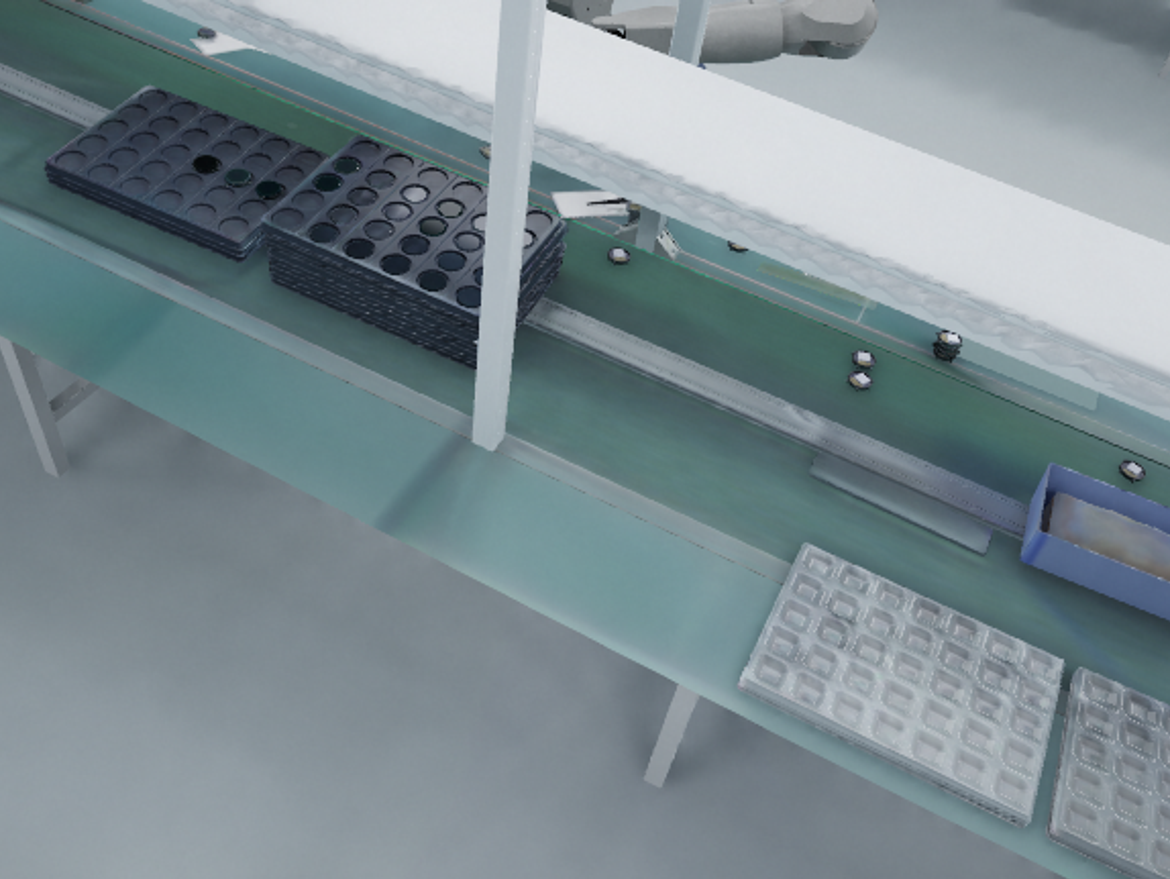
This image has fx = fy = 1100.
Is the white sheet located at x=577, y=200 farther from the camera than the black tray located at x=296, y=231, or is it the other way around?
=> white sheet
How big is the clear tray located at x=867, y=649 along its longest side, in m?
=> 0.40
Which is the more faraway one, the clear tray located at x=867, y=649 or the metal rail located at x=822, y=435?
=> metal rail
